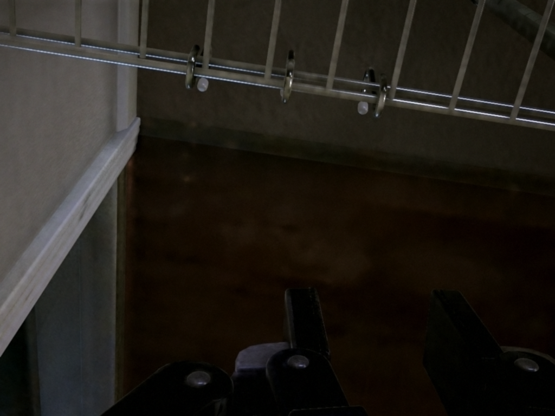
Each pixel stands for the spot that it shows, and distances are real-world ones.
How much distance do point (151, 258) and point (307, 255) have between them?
0.255m

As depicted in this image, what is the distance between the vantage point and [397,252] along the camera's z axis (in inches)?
40.54

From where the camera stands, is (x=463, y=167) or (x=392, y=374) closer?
(x=463, y=167)

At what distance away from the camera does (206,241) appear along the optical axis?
3.402 ft

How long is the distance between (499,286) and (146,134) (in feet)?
2.009

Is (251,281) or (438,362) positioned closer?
(438,362)

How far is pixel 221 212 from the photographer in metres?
1.011

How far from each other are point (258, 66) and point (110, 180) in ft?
1.803

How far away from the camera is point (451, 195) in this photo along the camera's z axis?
0.980 m

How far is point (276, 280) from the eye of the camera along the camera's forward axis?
1065 millimetres

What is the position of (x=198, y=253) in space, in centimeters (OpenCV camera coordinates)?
(-12.9, 7.4, 104.7)

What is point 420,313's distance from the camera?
108.2 centimetres

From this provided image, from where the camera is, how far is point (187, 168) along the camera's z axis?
0.979m

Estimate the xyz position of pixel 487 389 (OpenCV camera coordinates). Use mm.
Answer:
(40, 35, 123)

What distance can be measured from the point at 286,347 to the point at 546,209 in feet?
3.092

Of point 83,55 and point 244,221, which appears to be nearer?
point 83,55

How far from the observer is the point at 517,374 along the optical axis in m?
0.117

